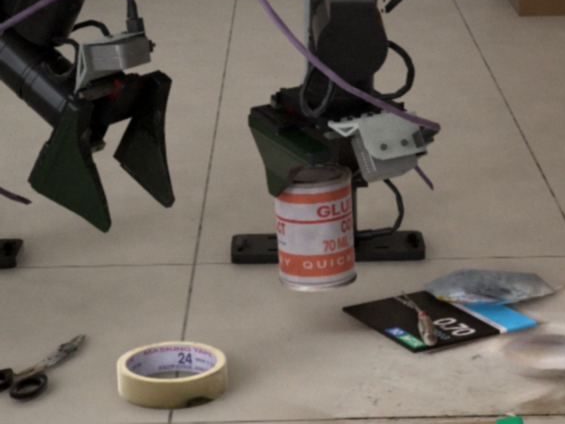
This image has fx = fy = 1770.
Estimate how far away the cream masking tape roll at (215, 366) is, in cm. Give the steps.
Physical span ~ 9.0 cm
Edge pixels: (118, 375), (227, 375)
Span in pixels = 227 - 118 = 109 px
Distance = focal length * physical span / span in pixels = 1770 * 9.0 / 109 = 146.1 cm
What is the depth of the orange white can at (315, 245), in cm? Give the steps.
Physical span ~ 7.9 cm
Edge pixels: (314, 205), (318, 290)
Span in pixels = sqrt((318 - 314)**2 + (290 - 205)**2) = 85 px
Distance = focal length * physical span / span in pixels = 1770 * 7.9 / 85 = 164.5 cm
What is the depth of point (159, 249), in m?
1.855
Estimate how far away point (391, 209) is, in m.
1.980
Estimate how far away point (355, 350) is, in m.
1.570
